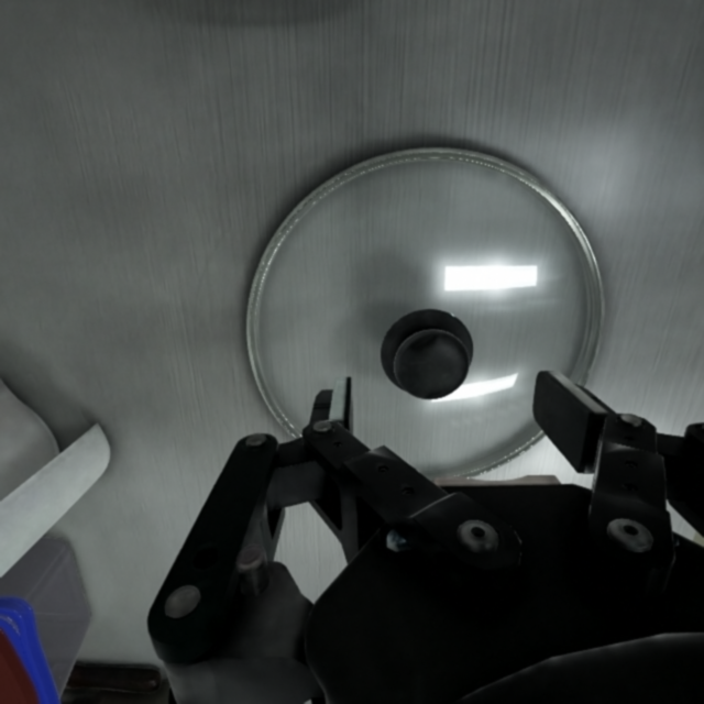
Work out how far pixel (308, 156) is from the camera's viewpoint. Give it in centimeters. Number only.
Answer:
25.0
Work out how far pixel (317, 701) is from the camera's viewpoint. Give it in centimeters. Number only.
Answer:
6.7
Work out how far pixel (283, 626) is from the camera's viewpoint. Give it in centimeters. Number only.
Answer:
6.9
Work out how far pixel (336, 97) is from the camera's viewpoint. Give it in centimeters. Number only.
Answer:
23.8
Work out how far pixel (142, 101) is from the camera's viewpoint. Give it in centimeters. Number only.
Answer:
24.0
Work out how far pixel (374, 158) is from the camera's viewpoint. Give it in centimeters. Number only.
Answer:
23.9
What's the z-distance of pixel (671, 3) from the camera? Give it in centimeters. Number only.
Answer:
21.9
